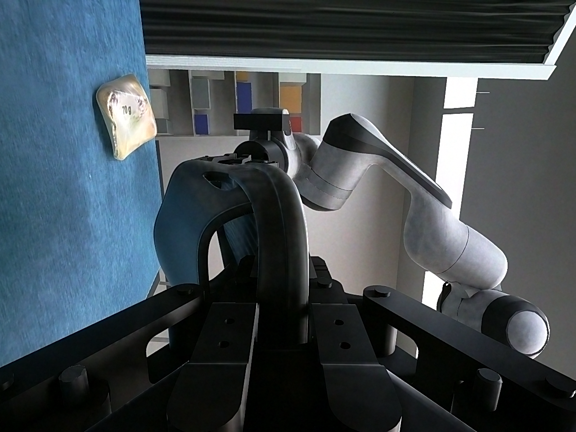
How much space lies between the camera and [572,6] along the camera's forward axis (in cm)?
83.9

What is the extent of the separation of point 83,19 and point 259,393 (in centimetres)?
49.0

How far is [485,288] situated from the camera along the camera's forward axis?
607mm

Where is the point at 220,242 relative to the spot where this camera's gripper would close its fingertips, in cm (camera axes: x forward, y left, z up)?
(18.3, 6.6, -0.2)

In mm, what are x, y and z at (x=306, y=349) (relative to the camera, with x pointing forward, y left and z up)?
(83, -5, -33)

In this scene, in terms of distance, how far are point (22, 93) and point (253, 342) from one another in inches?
12.36

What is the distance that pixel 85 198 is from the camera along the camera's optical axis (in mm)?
378

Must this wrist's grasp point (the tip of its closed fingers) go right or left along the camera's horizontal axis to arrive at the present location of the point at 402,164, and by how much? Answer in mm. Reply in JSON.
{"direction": "right", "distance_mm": 192}

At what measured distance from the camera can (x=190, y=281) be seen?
0.16 metres

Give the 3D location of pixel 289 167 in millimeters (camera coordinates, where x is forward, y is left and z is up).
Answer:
(548, -2, 80)

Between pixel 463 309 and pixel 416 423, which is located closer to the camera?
pixel 416 423

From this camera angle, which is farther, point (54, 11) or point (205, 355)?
point (54, 11)

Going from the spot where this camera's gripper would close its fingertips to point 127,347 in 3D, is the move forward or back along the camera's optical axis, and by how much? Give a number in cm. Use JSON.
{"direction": "back", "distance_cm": 6.7}

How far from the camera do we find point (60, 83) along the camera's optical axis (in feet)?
1.10

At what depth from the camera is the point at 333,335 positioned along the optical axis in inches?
3.03

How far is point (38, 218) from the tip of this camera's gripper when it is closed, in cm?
25.3

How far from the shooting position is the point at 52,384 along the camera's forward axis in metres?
0.07

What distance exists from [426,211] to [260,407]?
1.856ft

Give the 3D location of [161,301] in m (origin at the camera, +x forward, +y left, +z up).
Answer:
(0.100, 0.038, -0.026)

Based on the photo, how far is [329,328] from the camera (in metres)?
0.08

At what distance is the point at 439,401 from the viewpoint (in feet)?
0.29

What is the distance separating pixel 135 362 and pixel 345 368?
0.186ft

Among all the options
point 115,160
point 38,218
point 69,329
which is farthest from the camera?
point 115,160

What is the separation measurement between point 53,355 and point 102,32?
1.695ft

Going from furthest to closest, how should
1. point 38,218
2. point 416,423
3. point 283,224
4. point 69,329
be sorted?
point 69,329 → point 38,218 → point 283,224 → point 416,423

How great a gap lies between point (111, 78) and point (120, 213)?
0.20 metres

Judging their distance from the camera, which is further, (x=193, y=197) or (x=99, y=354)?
(x=193, y=197)
